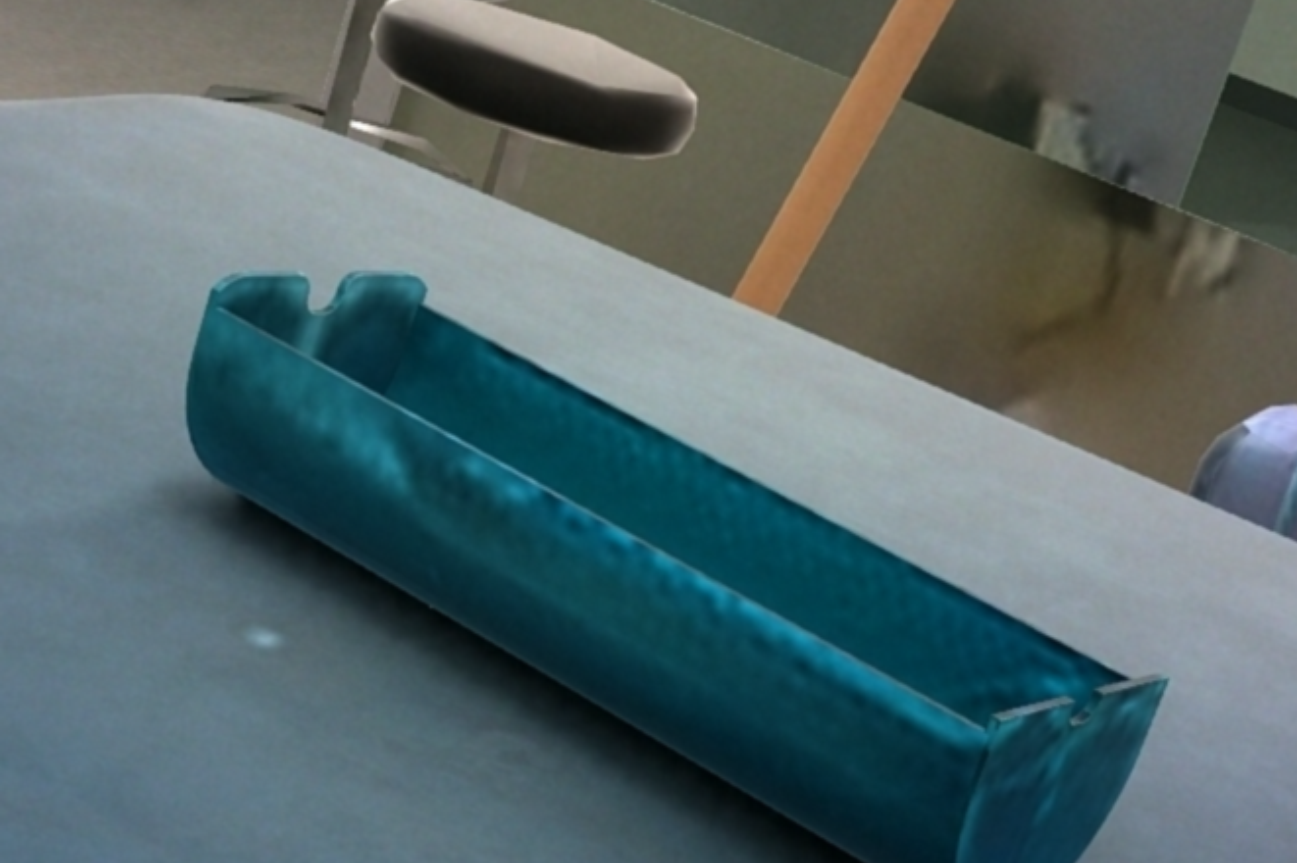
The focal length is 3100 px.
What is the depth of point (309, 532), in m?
0.552
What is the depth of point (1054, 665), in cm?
51.8
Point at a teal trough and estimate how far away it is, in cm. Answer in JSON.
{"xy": [517, 497], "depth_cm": 50.8}
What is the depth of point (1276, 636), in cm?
70.9
